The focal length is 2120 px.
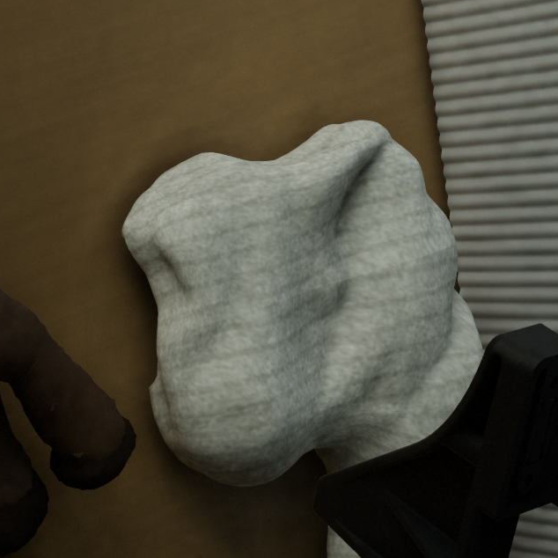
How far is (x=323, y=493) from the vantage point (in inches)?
25.71

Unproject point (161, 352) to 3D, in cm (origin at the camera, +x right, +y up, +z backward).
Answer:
(-3.9, -2.5, -71.0)

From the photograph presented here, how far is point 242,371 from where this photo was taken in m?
0.71

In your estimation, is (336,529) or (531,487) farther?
(336,529)

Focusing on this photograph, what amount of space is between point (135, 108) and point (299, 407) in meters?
0.12

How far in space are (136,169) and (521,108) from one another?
0.509ft

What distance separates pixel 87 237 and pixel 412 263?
4.55 inches

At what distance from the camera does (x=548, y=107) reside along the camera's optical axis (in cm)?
78.4

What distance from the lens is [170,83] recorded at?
0.74m

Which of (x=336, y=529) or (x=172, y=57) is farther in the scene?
(x=172, y=57)

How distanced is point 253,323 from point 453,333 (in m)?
0.09

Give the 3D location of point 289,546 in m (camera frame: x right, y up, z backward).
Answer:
(0.004, -0.098, -0.777)

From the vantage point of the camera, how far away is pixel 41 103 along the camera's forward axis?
70.6cm

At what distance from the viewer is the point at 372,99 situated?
810mm

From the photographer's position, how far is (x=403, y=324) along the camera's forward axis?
0.74m

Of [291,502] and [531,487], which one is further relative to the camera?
[291,502]

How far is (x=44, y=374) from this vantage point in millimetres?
654
